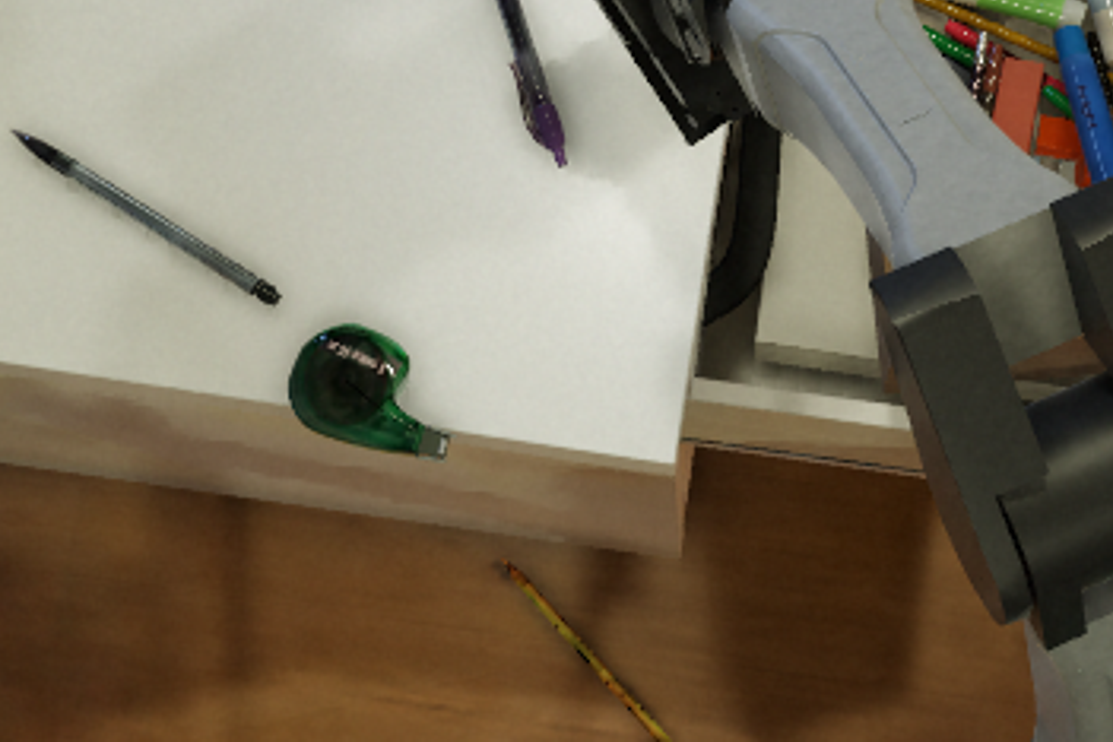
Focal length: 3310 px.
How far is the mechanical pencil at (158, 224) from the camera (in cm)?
157.2
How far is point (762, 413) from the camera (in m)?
1.786
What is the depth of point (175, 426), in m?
1.981
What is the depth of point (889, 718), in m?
2.176
